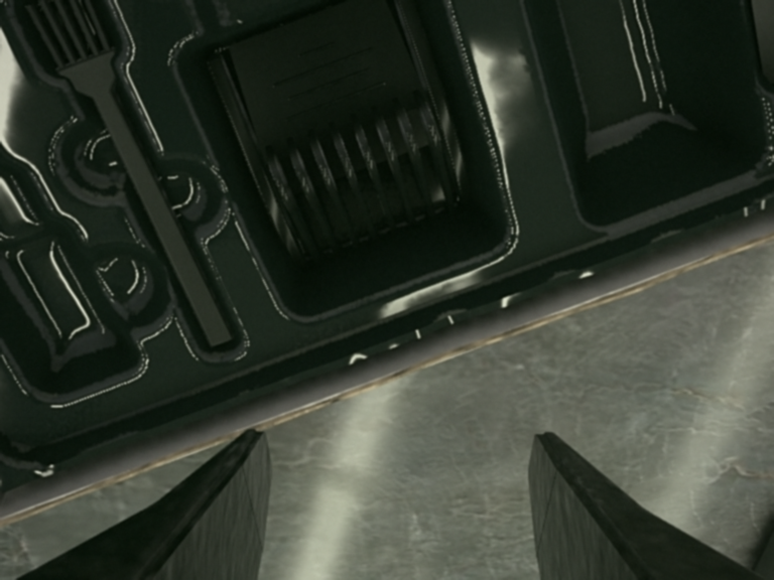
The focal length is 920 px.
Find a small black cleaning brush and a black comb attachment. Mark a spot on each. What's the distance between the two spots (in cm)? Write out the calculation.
Small black cleaning brush: at (177, 247), depth ≈ 19.8 cm
Black comb attachment: at (334, 74), depth ≈ 19.9 cm
Gap in the image plane ≈ 5.0 cm
Depth gap = 19.9 − 19.8 = 0.1 cm
Straight-line distance = √(gap in the image plane² + depth gap²) = √(5.0² + 0.1²) = 5.0 cm
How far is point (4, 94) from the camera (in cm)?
17.8
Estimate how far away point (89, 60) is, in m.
0.180
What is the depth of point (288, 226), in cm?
21.0
